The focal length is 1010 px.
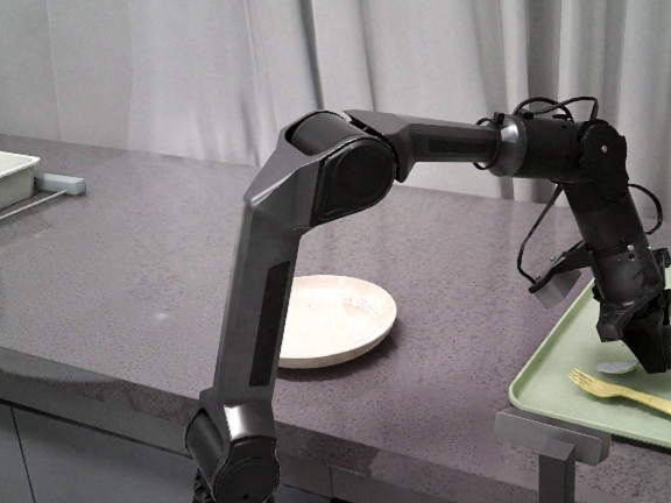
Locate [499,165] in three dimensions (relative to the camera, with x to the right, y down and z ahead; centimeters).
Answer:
(14.5, -7.6, 89.1)

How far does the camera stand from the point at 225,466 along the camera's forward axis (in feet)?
2.792

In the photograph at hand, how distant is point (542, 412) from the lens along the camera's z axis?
37.79 inches

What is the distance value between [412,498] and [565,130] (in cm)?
38.3

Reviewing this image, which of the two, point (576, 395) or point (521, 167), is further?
point (576, 395)

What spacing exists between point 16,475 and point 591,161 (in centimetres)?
85.0

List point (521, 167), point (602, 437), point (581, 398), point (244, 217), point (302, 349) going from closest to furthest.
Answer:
point (602, 437) < point (244, 217) < point (521, 167) < point (581, 398) < point (302, 349)

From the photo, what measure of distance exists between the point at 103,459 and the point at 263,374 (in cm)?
43.1

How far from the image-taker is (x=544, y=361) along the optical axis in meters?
1.063

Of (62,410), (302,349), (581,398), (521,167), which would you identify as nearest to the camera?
(521,167)

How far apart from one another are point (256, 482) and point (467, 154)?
33.7 centimetres

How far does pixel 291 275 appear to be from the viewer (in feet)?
2.751

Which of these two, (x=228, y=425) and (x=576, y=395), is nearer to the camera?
(x=228, y=425)

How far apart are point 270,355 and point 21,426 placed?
54.3 cm

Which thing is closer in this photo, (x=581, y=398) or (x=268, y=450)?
(x=268, y=450)

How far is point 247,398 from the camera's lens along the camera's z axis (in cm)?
86.5

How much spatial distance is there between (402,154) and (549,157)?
157mm

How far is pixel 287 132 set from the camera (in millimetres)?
860

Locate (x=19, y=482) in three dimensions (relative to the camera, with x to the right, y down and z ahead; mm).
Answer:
(-412, 301, 1319)

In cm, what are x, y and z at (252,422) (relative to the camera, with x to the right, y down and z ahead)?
(-7.1, 14.5, 85.8)

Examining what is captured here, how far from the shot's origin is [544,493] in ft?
2.255

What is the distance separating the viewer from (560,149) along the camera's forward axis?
0.897 metres

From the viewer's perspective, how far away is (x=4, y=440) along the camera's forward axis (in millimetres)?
1297
